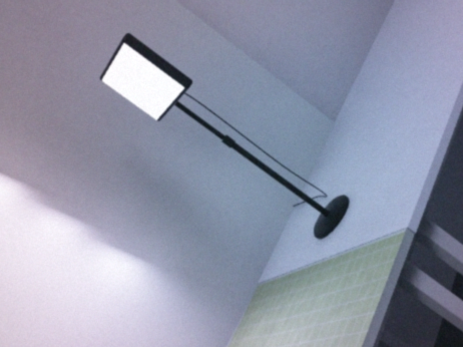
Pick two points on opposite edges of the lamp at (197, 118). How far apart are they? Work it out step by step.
True size ≈ 75.6 cm
Edges: (113, 55), (338, 224)
Size in pixels = sqrt((338 - 113)^2 + (224 - 55)^2) = 281 px
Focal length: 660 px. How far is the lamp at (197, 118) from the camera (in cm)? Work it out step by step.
Distance from the camera = focal length * true size / size in pixels = 660 * 75.6 / 281 = 177.6 cm
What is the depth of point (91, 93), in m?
2.030
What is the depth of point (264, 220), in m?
2.195
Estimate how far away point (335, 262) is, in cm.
168.8
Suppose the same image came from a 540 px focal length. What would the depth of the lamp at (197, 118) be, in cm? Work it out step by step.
Distance from the camera = focal length * true size / size in pixels = 540 * 75.6 / 281 = 145.3 cm
